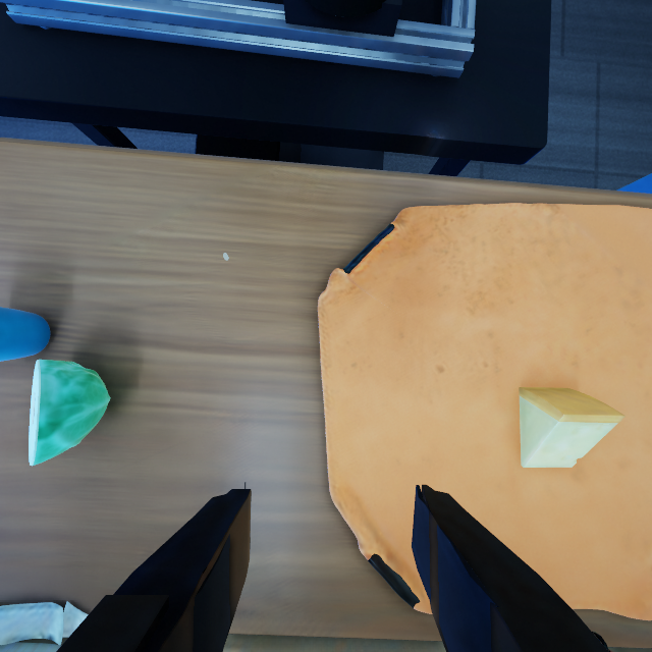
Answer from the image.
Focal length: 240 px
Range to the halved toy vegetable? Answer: About 12.3 cm from the camera.
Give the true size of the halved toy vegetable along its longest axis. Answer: Around 5.1 cm long.
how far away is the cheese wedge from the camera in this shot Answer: It's roughly 14.2 cm from the lens.
